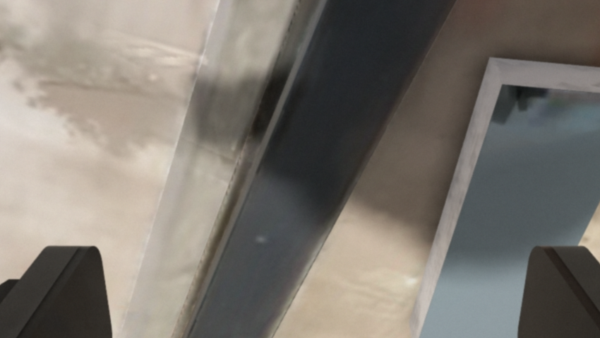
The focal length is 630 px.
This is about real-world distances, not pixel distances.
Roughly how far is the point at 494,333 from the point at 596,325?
0.221m

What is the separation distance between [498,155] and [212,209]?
114mm

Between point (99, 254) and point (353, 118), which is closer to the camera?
point (99, 254)

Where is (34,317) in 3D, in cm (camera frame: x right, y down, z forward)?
(-3.2, 1.8, 7.8)

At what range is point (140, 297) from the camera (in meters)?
0.293

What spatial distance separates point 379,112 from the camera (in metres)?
0.196

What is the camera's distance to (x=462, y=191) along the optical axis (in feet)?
0.784

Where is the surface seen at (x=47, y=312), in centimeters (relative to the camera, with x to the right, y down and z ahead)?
(-3.1, 1.8, 7.9)

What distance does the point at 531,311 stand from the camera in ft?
0.319

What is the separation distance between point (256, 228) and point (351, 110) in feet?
0.197

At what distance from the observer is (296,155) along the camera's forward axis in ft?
0.684

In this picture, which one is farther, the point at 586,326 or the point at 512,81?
the point at 512,81

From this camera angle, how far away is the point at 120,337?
1.023 ft

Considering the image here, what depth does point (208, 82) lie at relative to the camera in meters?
0.222

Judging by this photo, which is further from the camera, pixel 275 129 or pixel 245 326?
pixel 245 326

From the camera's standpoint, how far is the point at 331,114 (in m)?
0.198

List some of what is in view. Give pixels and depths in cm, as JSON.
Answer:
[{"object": "blue-grey block", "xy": [517, 150], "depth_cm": 22.1}, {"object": "long dark bar", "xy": [318, 119], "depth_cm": 20.0}]

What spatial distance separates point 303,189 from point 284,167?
0.011 m
